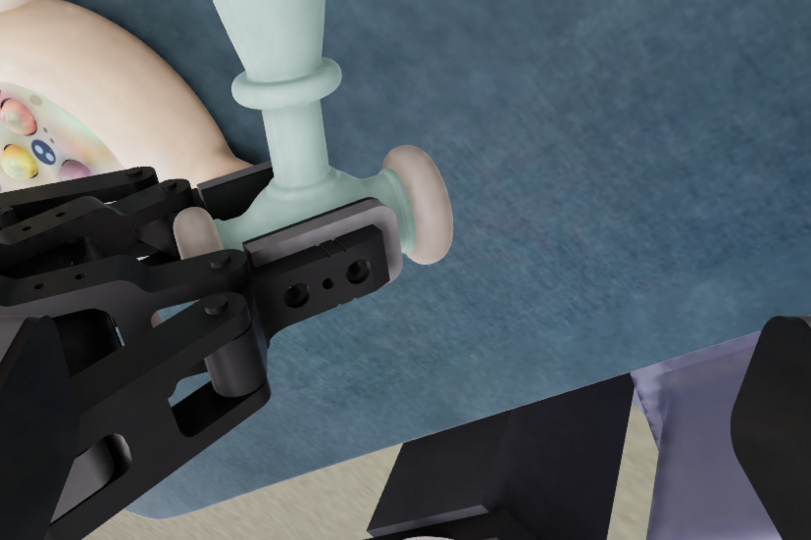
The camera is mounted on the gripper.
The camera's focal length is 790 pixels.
How far forward along the approach axis does point (x=431, y=124) sit relative to the gripper's fingertips?
1) 5.6 inches
2) 11.2 inches
3) 2.8 inches
2
I want to know the distance between the gripper fingertips and point (x=639, y=69).
1) 10.8 inches
2) 22.5 inches
3) 5.2 inches
1
is point (x=431, y=124) left of the jaws
1) No
2) Yes
1
